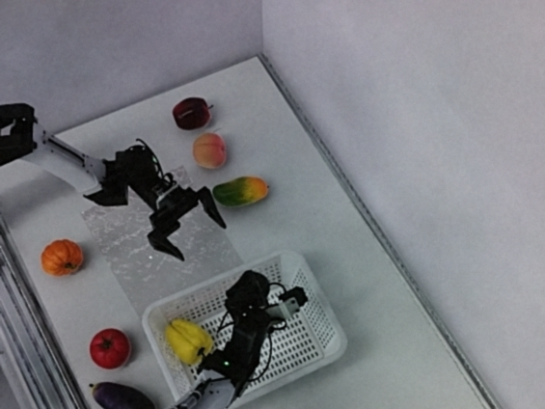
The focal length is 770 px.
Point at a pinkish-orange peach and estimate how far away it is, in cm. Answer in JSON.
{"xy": [203, 148], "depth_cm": 171.9}
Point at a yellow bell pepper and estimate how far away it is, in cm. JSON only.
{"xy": [187, 340], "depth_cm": 153.7}
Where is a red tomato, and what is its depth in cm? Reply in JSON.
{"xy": [107, 350], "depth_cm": 152.7}
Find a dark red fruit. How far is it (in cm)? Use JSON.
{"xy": [187, 116], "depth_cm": 176.2}
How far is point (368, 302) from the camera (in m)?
1.691
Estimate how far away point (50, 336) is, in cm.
161.9
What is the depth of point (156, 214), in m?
1.485
